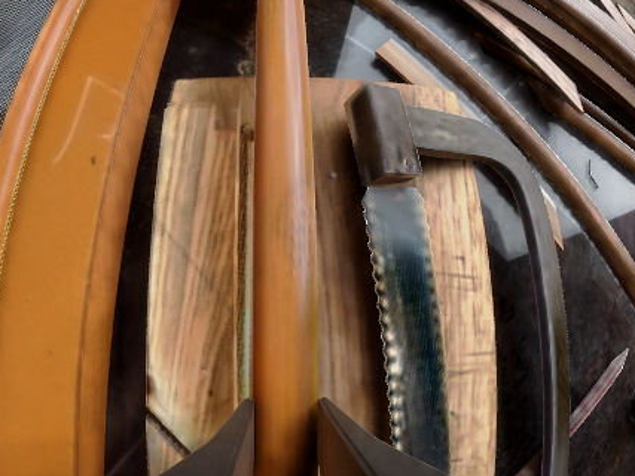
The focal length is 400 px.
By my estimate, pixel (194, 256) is 147mm from the camera.
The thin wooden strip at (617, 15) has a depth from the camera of 294mm.
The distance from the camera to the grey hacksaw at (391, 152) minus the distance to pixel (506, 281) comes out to -63mm.
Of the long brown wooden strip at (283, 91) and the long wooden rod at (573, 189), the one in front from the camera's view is the long brown wooden strip.
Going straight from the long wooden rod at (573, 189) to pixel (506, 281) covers 83mm.
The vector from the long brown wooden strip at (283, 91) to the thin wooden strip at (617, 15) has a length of 412mm.
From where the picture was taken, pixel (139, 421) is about 166mm away.
